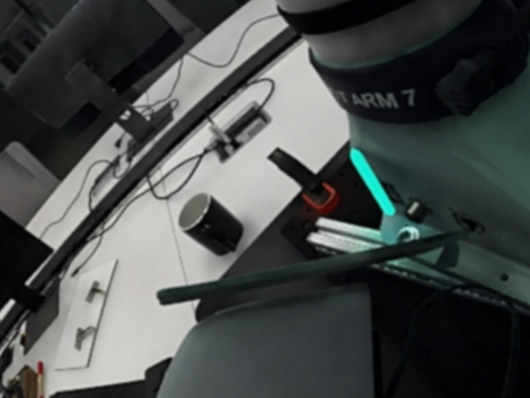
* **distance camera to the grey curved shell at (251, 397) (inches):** 6.1
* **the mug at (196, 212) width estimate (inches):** 3.2
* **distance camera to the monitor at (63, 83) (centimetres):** 117.3
